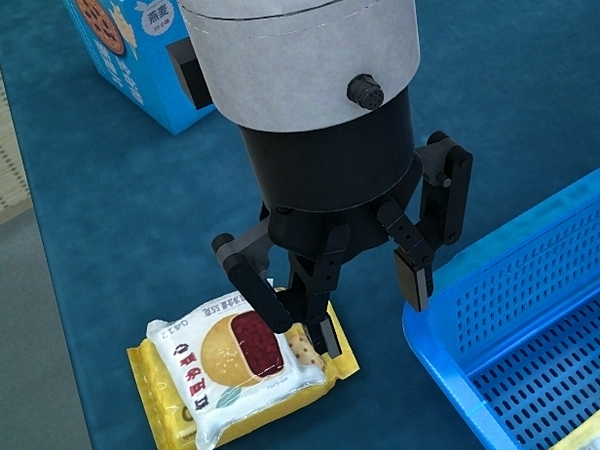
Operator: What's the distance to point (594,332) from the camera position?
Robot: 49.3cm
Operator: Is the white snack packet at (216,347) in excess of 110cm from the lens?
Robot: Nope
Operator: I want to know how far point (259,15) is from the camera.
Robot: 21.0cm
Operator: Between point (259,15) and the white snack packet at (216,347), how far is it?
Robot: 28.4cm
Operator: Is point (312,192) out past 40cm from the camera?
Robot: Nope
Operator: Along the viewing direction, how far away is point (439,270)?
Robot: 42.4cm
